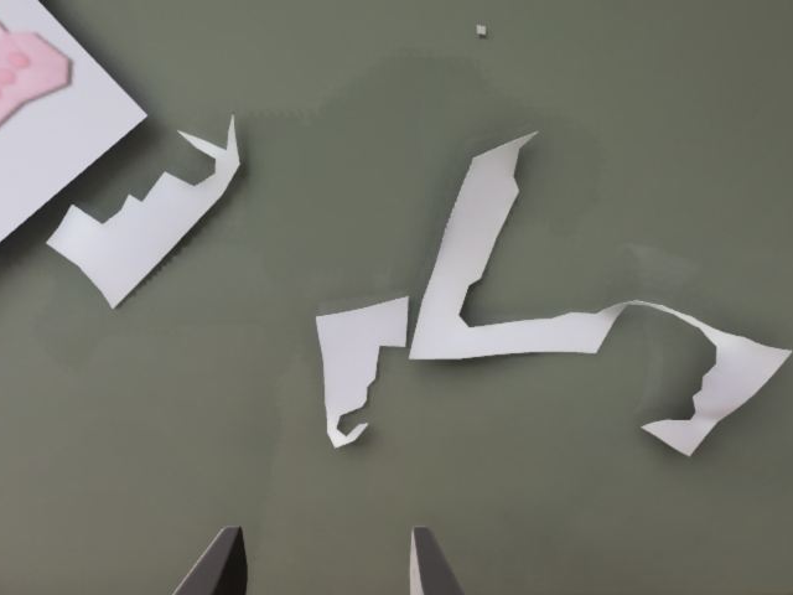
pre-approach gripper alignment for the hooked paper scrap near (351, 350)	4 mm to the right and 12 mm up
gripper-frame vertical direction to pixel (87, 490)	down
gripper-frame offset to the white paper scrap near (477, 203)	31 mm to the right, 52 mm up and 45 mm forward
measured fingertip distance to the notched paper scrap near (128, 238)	78 mm
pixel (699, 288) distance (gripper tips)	104 mm
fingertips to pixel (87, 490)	99 mm
